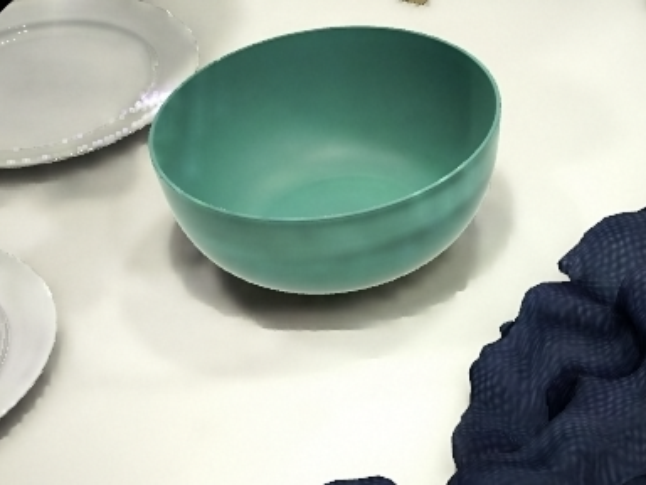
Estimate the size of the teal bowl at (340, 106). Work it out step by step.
True span ≈ 17.2 cm
Edge pixels: (163, 193), (499, 126)
Span in pixels = √((499 - 163)² + (193 - 126)²) = 343 px
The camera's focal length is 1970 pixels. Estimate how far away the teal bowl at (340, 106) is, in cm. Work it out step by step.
Distance from the camera = focal length × true span / span in pixels = 1970 × 17.2 / 343 = 98.8 cm
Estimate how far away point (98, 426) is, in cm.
88.3
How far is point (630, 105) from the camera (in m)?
1.046
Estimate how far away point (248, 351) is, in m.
0.914
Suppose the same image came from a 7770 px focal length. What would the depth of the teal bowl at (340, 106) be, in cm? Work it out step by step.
Distance from the camera = focal length × true span / span in pixels = 7770 × 17.2 / 343 = 389.6 cm
